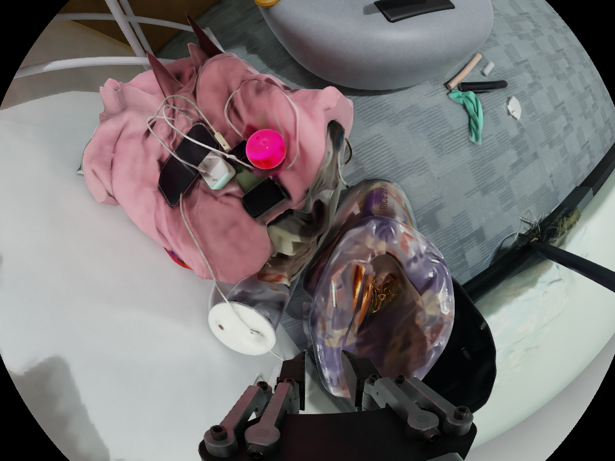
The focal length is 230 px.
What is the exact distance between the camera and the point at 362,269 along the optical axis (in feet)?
1.099

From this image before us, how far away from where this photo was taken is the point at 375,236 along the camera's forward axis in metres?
0.304

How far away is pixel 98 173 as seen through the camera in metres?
0.248

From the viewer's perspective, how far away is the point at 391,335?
42.8 centimetres

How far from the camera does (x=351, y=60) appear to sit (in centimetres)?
34.9

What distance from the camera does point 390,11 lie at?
260 mm

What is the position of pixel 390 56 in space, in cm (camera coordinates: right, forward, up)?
(15.5, 32.0, 32.4)

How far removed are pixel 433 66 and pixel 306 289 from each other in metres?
0.538

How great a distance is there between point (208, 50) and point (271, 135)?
0.212 meters

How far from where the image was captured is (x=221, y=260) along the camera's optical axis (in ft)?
1.124

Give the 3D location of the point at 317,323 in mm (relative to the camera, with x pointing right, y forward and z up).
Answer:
(16, 341, -148)

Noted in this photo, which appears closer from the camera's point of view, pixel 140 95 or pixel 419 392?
pixel 419 392

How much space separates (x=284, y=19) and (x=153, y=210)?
0.441m

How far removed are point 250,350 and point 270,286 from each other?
0.140 metres

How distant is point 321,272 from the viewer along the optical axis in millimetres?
395

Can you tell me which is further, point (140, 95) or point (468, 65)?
point (468, 65)

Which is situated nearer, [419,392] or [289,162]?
[419,392]
